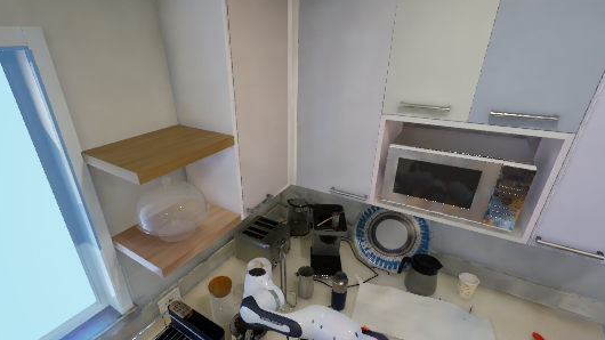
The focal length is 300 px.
For a two-finger grasp, how wide is the glass cake cover at [164, 207]?
(a) 36.2 centimeters
(b) 16.7 centimeters
(c) 24.6 centimeters
Answer:
c
From the camera's point of view, which is nearer: the cabinet door at [251, 22] or the white sheet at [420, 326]?
(a) the white sheet
(b) the cabinet door
Answer:
b
